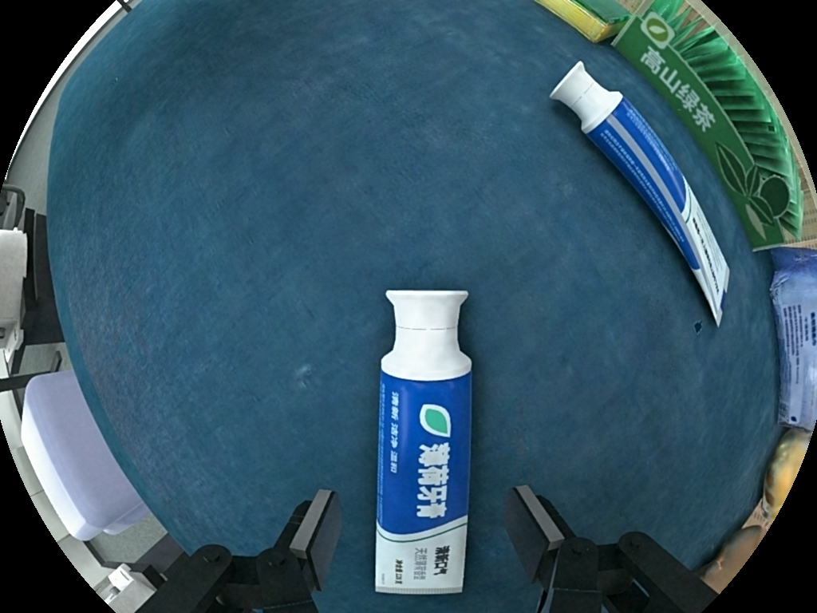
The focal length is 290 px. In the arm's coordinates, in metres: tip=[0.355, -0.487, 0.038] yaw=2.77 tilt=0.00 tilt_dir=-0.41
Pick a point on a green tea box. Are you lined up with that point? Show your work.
Green tea box: at (672, 107)
Where the gripper would land: (423, 496)
Offset right in the picture ≈ 0.228 m
Offset up in the picture ≈ 0.255 m
Picture right, in the arm's axes = (cos(yaw), sin(yaw)) = (cos(2.77), sin(2.77)) = (-0.932, 0.363)
Picture up, in the arm's axes = (-sin(yaw), cos(yaw)) = (-0.363, -0.932)
Move = offset right × picture right + offset up × picture up = 0.228 × (-0.932, 0.363) + 0.255 × (-0.363, -0.932) = (-0.305, -0.155) m
Target = tip + move = (0.355, -0.487) + (-0.305, -0.155) = (0.050, -0.642) m
Distance to move = √((-0.305)² + (-0.155)²) = 0.342 m
Lined up (within 0.02 m)? 0.342 ≥ 0.02, so no
